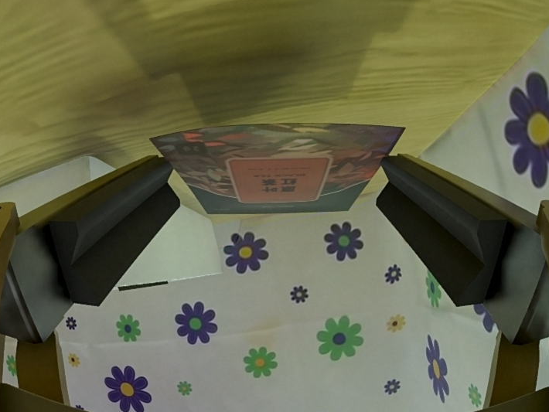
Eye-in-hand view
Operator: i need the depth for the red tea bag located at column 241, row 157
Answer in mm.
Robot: 108
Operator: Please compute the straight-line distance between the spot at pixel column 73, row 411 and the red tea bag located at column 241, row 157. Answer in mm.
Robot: 97
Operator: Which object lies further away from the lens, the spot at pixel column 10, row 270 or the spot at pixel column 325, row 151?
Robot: spot at pixel column 325, row 151
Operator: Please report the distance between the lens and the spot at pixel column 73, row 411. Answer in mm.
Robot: 16
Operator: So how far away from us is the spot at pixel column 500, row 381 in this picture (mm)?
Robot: 39
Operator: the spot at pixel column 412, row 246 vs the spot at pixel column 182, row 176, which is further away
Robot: spot at pixel column 182, row 176
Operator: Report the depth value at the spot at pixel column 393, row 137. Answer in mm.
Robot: 98
